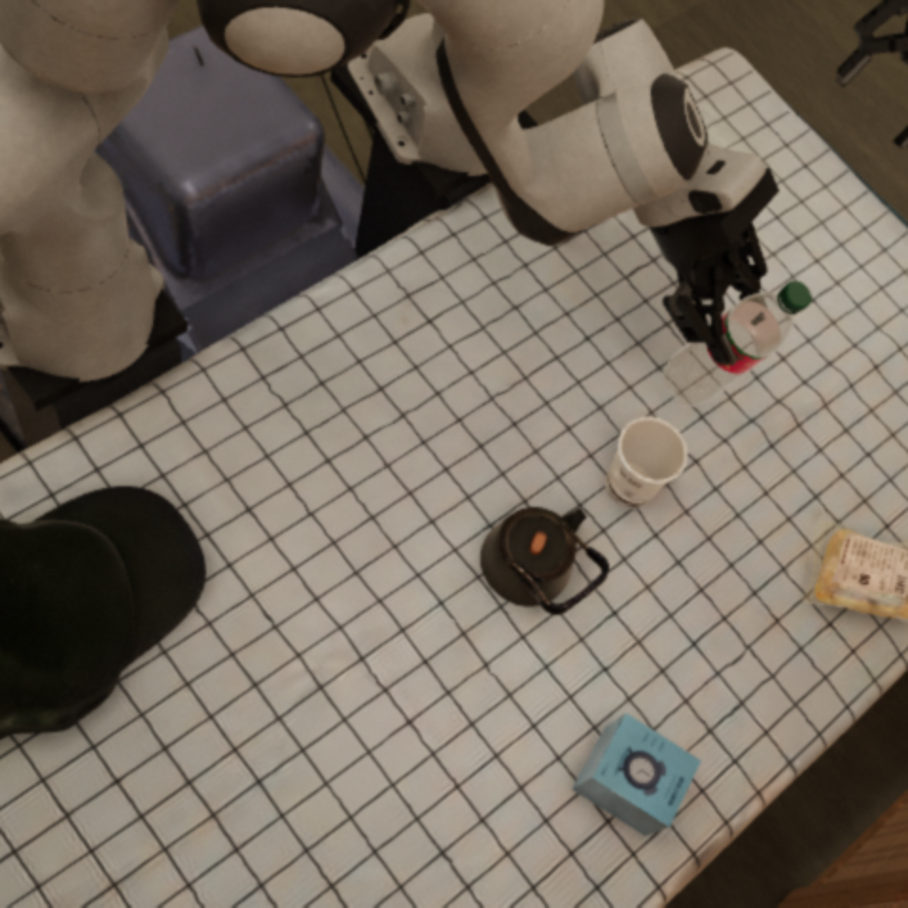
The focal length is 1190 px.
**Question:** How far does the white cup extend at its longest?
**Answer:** Approximately 10.2 centimeters

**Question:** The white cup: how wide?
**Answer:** Approximately 7.1 centimeters

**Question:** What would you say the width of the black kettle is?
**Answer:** Approximately 10.5 centimeters

